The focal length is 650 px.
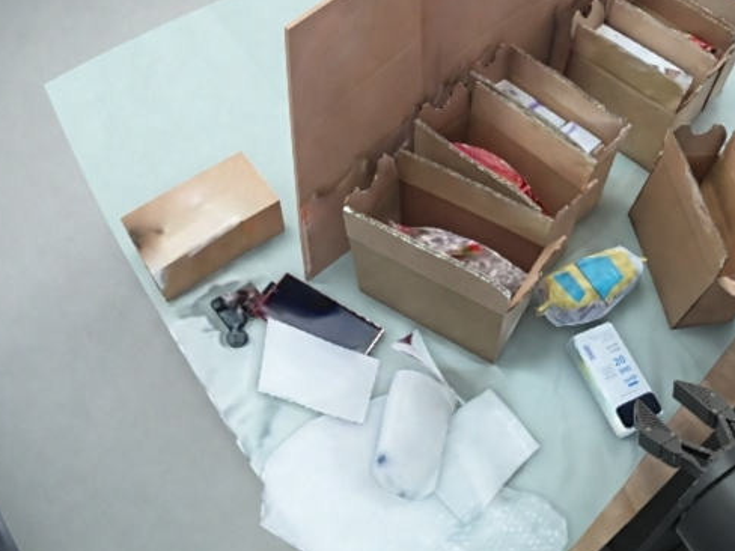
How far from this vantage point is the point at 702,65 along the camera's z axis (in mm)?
904

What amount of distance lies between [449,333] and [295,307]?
0.676 feet

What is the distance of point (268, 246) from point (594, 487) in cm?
55.0

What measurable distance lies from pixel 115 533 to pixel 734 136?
4.395ft

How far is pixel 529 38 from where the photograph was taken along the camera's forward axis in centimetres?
97.5

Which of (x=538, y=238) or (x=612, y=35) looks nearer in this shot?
(x=538, y=238)

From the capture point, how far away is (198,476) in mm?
1273

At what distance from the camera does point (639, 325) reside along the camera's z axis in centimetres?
85.2

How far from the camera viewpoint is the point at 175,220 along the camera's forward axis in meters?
0.857

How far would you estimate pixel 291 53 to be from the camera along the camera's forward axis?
0.573 meters

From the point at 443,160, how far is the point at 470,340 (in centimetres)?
23.1

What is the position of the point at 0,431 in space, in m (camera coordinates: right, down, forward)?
(-0.861, 0.343, 1.317)

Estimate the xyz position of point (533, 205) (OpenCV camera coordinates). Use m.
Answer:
(0.189, -0.081, 0.721)

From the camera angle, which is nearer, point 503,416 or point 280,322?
point 503,416

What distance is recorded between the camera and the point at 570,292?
804mm

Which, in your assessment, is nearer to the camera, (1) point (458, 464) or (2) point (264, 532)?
(1) point (458, 464)

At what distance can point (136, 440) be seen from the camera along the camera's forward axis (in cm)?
131.3
